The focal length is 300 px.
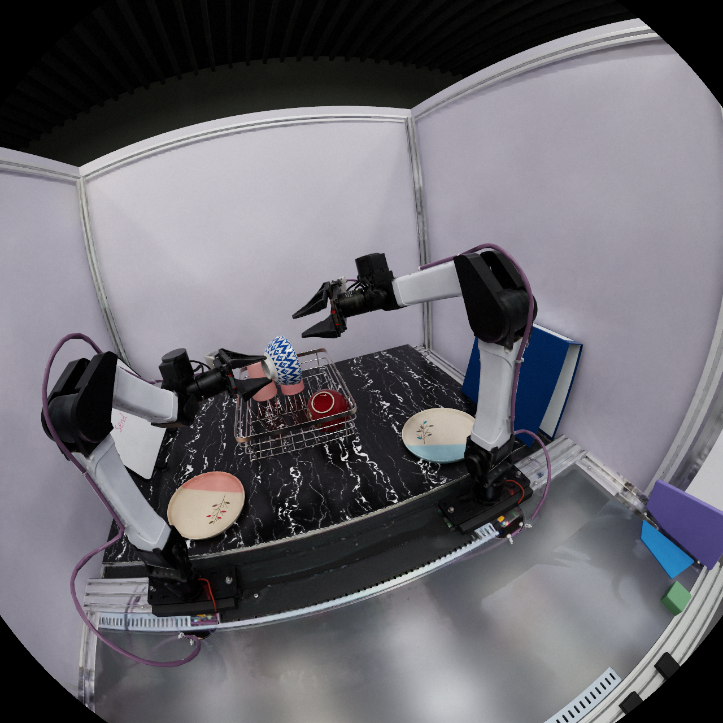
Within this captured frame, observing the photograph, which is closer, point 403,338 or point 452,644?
point 452,644

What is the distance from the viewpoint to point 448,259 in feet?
1.446

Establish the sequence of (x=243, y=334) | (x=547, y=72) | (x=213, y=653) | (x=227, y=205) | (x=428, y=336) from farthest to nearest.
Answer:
(x=428, y=336) → (x=243, y=334) → (x=227, y=205) → (x=547, y=72) → (x=213, y=653)

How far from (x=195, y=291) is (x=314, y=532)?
0.850m

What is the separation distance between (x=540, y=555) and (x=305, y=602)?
1.385ft

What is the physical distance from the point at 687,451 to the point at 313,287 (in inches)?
46.88

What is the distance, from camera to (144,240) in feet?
2.587

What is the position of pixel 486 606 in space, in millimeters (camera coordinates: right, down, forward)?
(201, 395, 350)

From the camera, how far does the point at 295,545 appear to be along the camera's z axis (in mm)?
520

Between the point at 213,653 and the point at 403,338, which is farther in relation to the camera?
the point at 403,338

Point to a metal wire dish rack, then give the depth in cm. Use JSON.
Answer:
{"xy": [325, 418], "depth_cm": 69.7}

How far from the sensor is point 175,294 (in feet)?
2.960

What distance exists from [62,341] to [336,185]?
3.175 feet

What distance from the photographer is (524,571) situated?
388mm

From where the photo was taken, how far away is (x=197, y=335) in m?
0.988

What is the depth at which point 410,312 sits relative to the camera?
1262 millimetres

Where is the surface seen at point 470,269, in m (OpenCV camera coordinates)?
(0.141, -0.119, 0.365)

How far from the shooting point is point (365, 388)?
100.5cm
